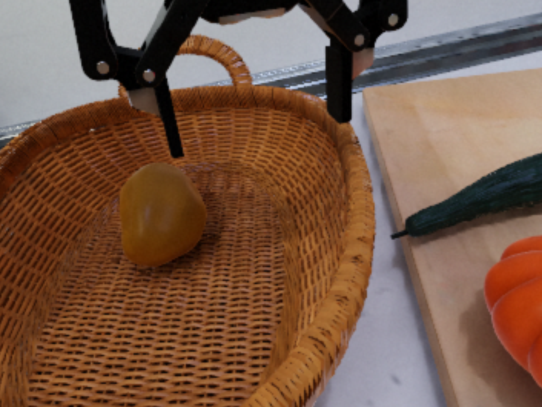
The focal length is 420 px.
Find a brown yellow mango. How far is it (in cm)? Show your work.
Pixel: (171, 201)
Endpoints: (119, 215), (207, 215)
Size in the image = 207 - 119 = 88 px
True size ≈ 6.2 cm
Distance from the camera = focal length * true size / size in the image = 420 * 6.2 / 88 = 29.6 cm
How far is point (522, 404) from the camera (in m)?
0.18
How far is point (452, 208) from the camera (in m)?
0.26
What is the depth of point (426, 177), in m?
0.33
